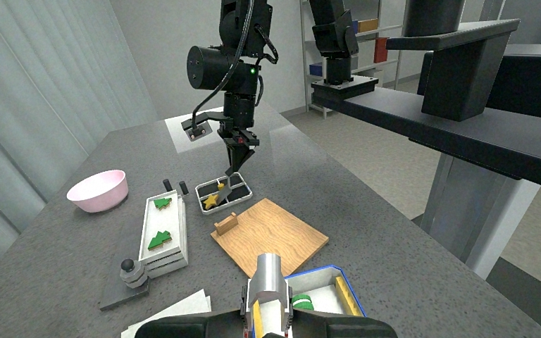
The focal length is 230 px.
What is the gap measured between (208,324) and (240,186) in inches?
17.33

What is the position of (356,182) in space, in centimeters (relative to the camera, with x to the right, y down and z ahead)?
(18.4, 2.8, 49.6)

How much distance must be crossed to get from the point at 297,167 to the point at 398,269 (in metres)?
0.317

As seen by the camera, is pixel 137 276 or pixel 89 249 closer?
pixel 137 276

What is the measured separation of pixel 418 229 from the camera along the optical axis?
370mm

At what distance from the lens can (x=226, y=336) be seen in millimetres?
118

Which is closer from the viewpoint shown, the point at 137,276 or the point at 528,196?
the point at 137,276

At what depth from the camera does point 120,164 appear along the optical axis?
2.432 feet

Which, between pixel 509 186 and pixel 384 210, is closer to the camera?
pixel 384 210

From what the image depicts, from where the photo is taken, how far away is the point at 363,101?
523 millimetres

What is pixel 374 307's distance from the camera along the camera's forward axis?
282mm

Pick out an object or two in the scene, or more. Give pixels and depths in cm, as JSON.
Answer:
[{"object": "tree", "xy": [164, 236], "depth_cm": 36.8}, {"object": "board", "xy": [235, 234], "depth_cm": 40.3}, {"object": "spatula", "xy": [227, 187], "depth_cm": 49.6}, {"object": "pink bowl", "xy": [82, 194], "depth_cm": 55.1}]

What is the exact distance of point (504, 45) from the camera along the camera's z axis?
331 millimetres

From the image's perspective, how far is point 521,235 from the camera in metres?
1.210

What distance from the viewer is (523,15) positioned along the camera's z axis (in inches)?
15.81

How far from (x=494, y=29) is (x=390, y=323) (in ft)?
1.292

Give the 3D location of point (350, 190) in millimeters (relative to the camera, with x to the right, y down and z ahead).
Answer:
(165, 44, 475)

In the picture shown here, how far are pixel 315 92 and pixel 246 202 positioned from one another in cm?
35.8
